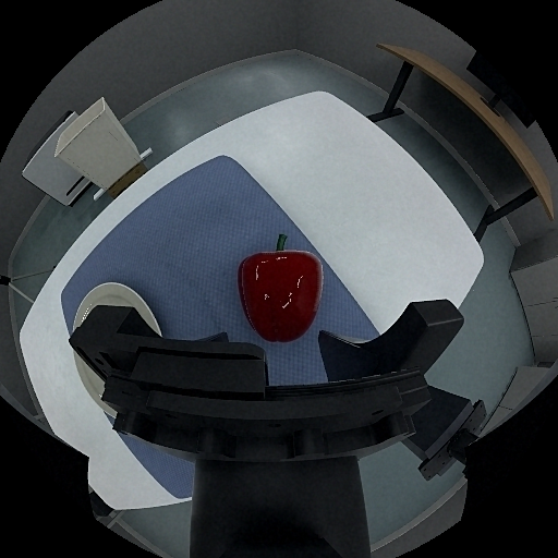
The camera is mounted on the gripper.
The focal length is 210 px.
Question: What distance separates the spot at pixel (298, 219) from the camera in m?
Answer: Approx. 0.303 meters

Question: the depth at the beige bin located at (100, 143) in m?
Answer: Approx. 0.614 meters

Question: Depth estimate for the red pepper located at (276, 282), please. In m, please.
Answer: Approx. 0.165 meters

Question: Is the spot at pixel (213, 300) at a shallower depth than the spot at pixel (427, 279)? Write 1 for yes and 0 for no.
Answer: 1

Question: Using depth, how far is the beige bin located at (100, 143) from the spot at pixel (111, 130) in m?
Answer: Approx. 0.089 meters

Question: What distance separates the spot at pixel (174, 282) from the camera in m?
Answer: Approx. 0.237 meters

Question: How far away does the spot at pixel (149, 225) sit from the point where this was shot in m?
Answer: Approx. 0.254 meters

Question: I need to know which of the spot at pixel (111, 130) and the spot at pixel (268, 119) is farther from the camera.
Answer: The spot at pixel (111, 130)

